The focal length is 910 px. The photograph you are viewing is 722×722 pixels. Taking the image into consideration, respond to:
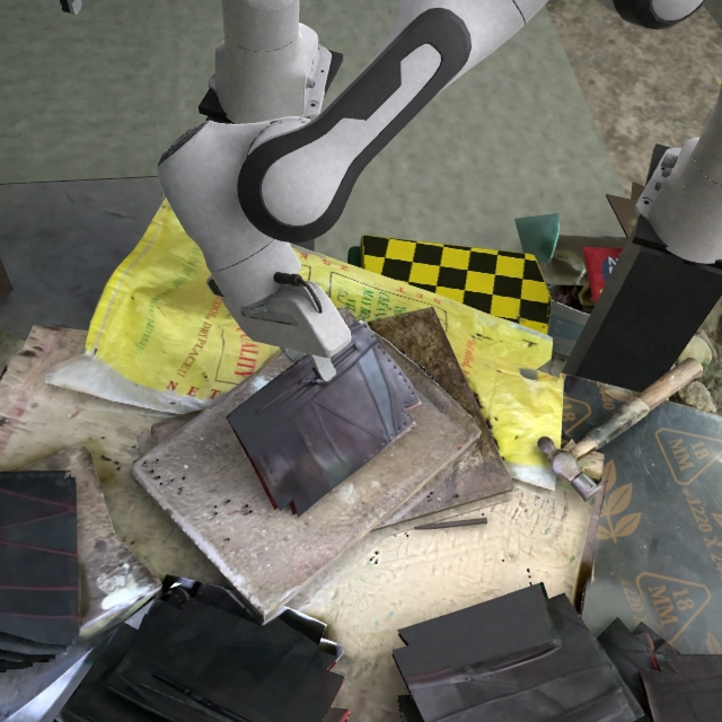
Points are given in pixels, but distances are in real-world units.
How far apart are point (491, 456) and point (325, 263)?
1.363 feet

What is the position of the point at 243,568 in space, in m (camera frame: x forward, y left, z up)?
(1.027, 0.133, -0.233)

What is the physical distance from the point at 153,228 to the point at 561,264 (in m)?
1.158

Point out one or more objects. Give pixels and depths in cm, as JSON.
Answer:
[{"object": "flat rectangular slab", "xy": [455, 484], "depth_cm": 112.4}]

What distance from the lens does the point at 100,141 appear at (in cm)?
230.6

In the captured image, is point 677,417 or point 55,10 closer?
point 677,417

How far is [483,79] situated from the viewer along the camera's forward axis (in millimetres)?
2597

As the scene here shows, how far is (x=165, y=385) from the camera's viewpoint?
1180mm

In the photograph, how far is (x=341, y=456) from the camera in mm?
1072

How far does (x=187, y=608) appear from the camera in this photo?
1001 mm

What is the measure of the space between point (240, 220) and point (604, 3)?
41.7 centimetres

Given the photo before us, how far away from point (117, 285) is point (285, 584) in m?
0.487

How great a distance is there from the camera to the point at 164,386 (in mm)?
1178

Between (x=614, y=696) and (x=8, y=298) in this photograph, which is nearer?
(x=614, y=696)

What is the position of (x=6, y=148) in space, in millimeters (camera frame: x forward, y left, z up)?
(2258, 877, 526)

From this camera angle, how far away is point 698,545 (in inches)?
43.53

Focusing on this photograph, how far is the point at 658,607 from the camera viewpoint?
1061 mm

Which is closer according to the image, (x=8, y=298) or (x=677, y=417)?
(x=677, y=417)
